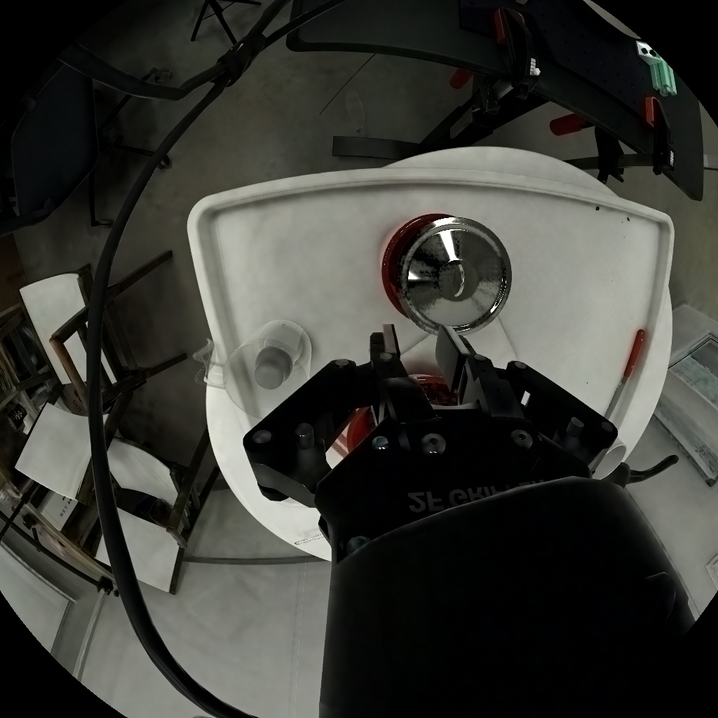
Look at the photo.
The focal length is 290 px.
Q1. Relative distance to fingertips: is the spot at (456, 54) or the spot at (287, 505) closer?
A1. the spot at (456, 54)

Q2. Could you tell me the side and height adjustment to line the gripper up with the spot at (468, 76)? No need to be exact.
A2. right by 10 cm, up by 27 cm

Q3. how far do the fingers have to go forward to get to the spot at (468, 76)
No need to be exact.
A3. 22 cm

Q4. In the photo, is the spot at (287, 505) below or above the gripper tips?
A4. below

